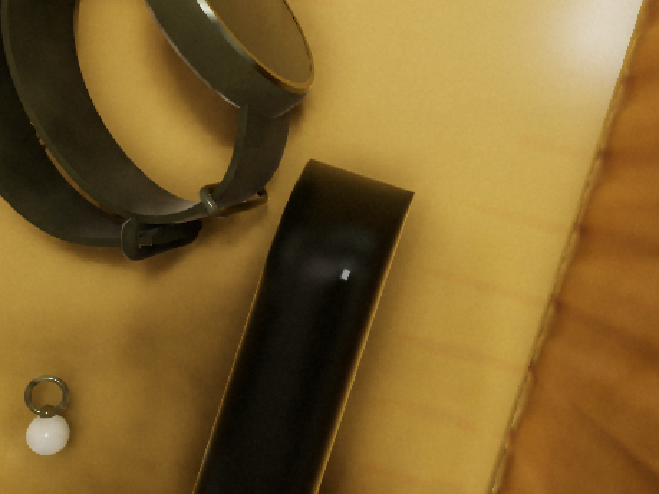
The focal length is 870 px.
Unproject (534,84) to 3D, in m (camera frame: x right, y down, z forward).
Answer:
(0.041, -0.033, 0.170)

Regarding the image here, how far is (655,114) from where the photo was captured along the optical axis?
0.492 ft

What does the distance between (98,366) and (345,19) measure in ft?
0.29

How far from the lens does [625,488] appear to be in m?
0.13

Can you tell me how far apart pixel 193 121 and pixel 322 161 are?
28mm

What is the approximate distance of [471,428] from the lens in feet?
0.58

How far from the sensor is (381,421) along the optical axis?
7.04 inches

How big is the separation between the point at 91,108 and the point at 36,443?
0.07 metres

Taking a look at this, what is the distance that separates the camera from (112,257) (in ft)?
0.60

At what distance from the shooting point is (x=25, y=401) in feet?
0.60

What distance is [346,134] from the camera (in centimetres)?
17.6

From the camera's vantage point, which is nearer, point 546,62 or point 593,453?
point 593,453

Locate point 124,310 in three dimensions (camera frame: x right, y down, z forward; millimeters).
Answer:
(-42, 13, 185)

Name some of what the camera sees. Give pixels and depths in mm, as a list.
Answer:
- dark wristwatch [12,52]: 163 mm
- white pearl earring [48,435]: 180 mm
- black curved bar [297,401]: 156 mm

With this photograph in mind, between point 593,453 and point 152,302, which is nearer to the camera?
point 593,453

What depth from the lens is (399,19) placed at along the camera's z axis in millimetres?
173

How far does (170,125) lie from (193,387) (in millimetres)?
54
